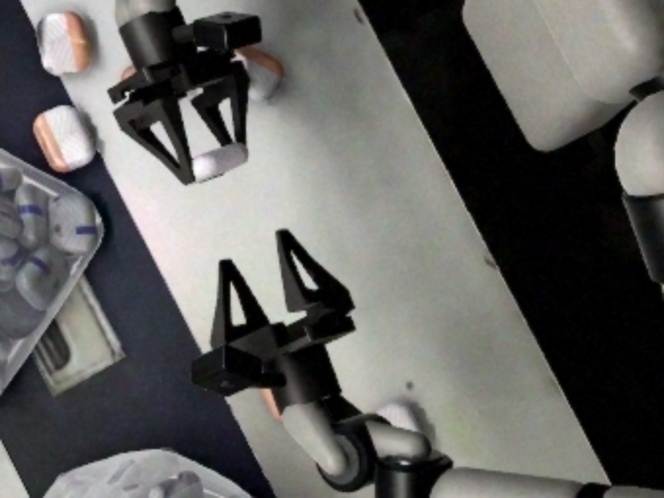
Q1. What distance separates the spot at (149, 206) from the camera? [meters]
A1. 1.27 m

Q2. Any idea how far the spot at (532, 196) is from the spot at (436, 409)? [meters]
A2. 0.67 m

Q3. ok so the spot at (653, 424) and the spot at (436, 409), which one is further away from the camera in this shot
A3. The spot at (653, 424)

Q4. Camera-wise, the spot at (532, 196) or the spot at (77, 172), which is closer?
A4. The spot at (77, 172)

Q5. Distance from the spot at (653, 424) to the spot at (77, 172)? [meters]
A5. 1.13 m

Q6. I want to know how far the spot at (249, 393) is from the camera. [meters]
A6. 1.25 m

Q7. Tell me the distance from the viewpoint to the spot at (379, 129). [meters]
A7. 1.29 m

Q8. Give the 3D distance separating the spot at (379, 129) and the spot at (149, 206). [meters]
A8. 0.24 m

